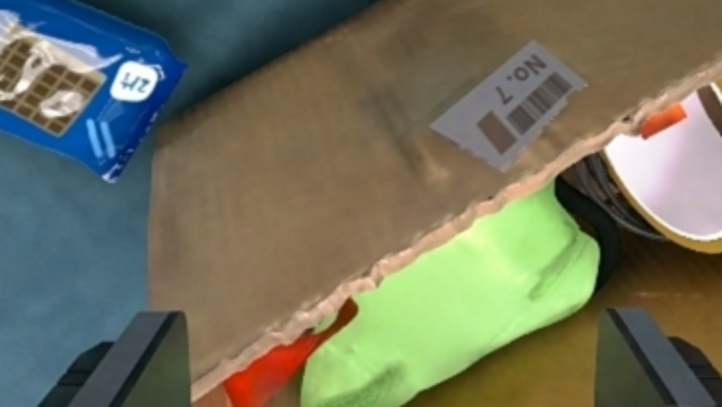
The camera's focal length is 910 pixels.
What's the difference between how far the spot at x=97, y=91 is and how far the spot at x=67, y=376 is from the camera? Reply in plain English.
About 17.1 centimetres further away.

Please determine whether the spot at x=201, y=89 is closer to the camera than the spot at x=601, y=58. Write 1 for yes and 0 for no.
0

What's the camera depth reading for the spot at x=626, y=258? Reply in plain English.
Around 35.5 centimetres.

Tell me the distance between the spot at x=201, y=89 and the spot at x=250, y=105. Reply in plain English.
Somewhere around 3.3 centimetres.

how far away is the spot at x=30, y=40 from the camera in this shot
Reply in plain English.
29.4 centimetres, roughly.

Can you tell how far the spot at x=250, y=105 is from the camera? Reply in plain English.
Somewhere near 31.9 centimetres.

